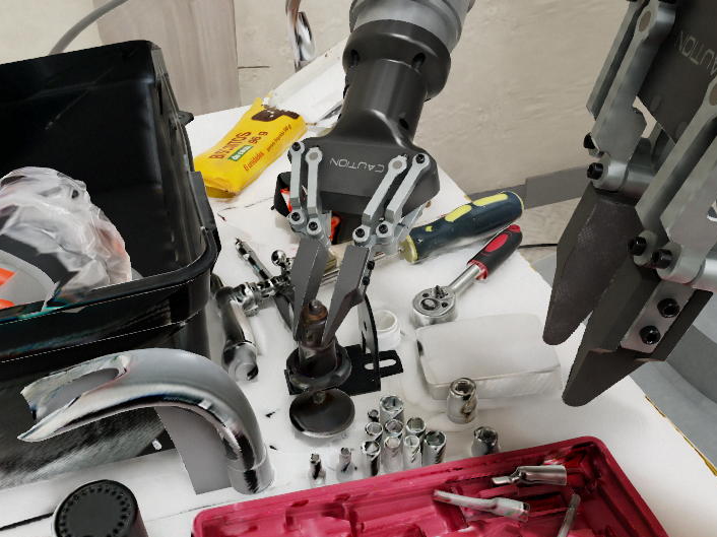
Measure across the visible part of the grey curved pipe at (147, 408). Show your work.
Actual size: about 13.2 cm
Opposite edges: (42, 376), (266, 446)
Size in pixels = sqrt((266 - 42)^2 + (446 - 376)^2) = 235 px
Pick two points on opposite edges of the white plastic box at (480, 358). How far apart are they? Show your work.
Actual size: about 8.5 cm
Opposite edges: (422, 367), (554, 348)
Size in pixels = sqrt((554 - 422)^2 + (367 - 348)^2) = 133 px
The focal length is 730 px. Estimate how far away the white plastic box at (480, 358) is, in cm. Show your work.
Depth = focal length * actual size / size in pixels = 730 * 8.5 / 133 = 46.7 cm
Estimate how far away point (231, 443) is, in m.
0.404
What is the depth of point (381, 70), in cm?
44.1
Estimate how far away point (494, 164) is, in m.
1.460
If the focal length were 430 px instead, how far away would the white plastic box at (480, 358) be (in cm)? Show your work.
Depth = focal length * actual size / size in pixels = 430 * 8.5 / 133 = 27.5 cm
